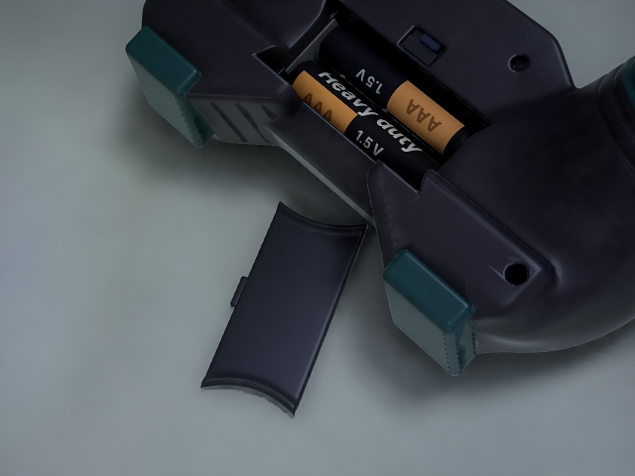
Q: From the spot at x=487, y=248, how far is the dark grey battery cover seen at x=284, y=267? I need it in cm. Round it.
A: 6
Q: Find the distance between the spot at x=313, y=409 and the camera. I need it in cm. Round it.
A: 33
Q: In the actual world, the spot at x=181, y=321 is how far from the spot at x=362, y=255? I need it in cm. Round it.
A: 4
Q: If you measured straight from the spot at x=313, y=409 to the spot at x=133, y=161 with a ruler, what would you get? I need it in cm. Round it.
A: 8
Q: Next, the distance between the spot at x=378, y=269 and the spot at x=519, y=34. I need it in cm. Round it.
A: 6
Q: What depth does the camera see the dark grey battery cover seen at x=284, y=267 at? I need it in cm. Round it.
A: 35
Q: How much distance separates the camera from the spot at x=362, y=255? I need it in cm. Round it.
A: 35
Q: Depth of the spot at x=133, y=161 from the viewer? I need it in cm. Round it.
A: 37
